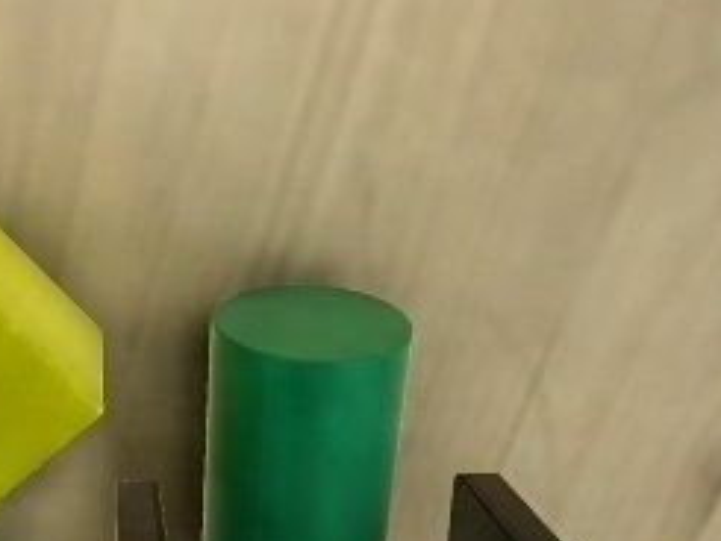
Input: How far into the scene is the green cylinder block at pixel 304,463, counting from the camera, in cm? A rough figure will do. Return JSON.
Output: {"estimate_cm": 15}
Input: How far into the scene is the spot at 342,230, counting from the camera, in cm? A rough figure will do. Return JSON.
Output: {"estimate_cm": 17}
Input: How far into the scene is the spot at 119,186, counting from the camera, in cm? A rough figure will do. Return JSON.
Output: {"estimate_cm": 16}
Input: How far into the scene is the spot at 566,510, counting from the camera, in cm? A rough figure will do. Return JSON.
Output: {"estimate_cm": 20}
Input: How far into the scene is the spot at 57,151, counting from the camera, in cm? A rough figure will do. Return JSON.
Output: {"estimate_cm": 16}
